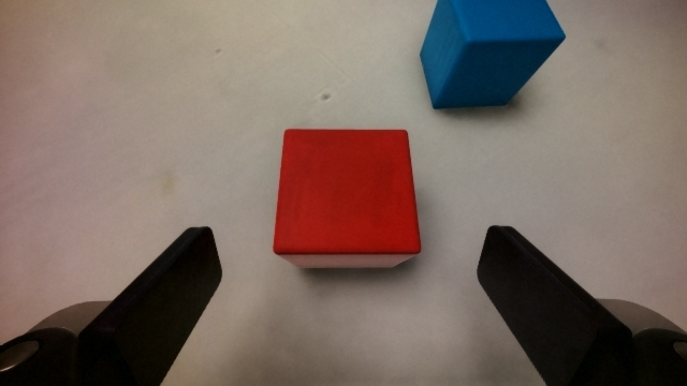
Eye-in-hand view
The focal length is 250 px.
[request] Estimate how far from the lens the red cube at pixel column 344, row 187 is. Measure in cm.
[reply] It's about 9.2 cm away.
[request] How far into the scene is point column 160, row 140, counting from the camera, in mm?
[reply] Looks like 155 mm.
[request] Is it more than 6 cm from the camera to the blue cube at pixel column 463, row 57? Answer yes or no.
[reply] yes
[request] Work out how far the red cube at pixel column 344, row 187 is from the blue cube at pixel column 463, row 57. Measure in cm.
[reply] It's about 9.7 cm.
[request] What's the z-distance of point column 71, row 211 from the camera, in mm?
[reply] 138 mm or so.
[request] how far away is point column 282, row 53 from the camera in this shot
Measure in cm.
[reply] Its depth is about 18.4 cm.
